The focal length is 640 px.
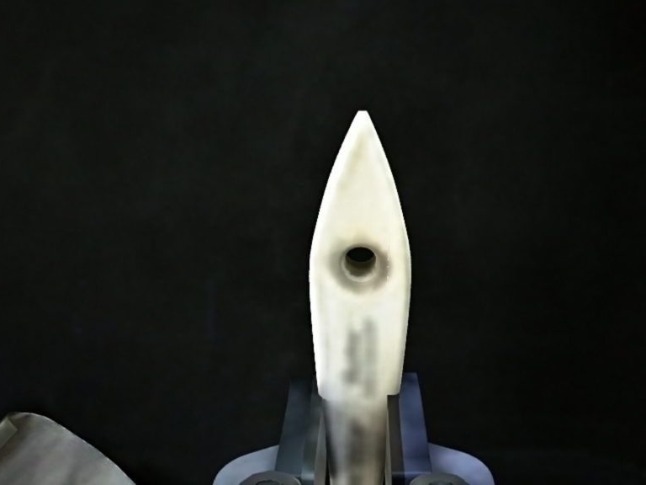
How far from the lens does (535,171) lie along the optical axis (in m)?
0.18

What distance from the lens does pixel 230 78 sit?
6.77 inches

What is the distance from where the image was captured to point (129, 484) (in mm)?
211

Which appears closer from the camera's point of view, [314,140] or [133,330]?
[314,140]

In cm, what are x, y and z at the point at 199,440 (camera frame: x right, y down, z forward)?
(-4.0, 6.5, 21.0)

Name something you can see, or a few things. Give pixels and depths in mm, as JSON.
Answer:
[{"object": "paint brush", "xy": [352, 296], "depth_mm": 131}]

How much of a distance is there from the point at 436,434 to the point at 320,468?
87 millimetres

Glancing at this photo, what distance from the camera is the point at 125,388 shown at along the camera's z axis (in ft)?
0.67

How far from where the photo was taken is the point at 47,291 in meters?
0.20

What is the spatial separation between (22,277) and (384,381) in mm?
119

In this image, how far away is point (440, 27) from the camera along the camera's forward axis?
0.541 feet

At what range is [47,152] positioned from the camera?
18.1 cm

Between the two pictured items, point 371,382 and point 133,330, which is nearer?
point 371,382

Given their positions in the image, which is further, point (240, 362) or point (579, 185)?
point (240, 362)

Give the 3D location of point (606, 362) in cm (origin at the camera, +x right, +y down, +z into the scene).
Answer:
(8.9, 3.7, 19.5)

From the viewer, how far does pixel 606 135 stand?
17.2 cm

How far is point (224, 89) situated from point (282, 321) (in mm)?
70
